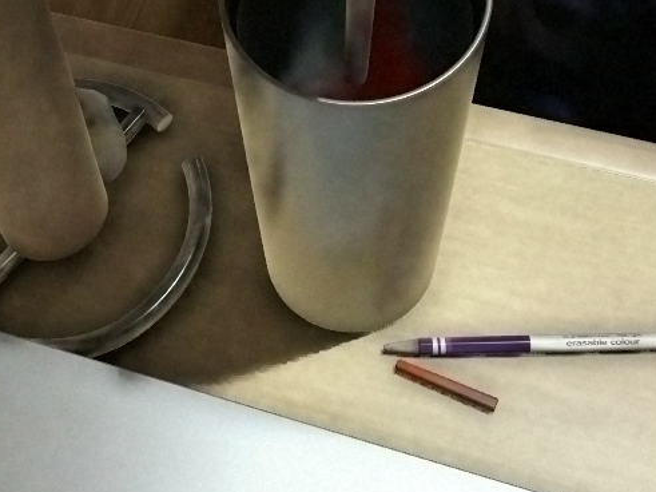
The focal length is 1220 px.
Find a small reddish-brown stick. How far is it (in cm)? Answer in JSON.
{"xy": [445, 387], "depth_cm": 48.5}
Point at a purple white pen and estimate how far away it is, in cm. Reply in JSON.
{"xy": [597, 338], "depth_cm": 49.0}
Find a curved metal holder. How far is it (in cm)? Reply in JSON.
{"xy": [203, 209], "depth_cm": 52.5}
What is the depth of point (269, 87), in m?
0.346
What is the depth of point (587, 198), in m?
0.529
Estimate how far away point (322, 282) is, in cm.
45.8
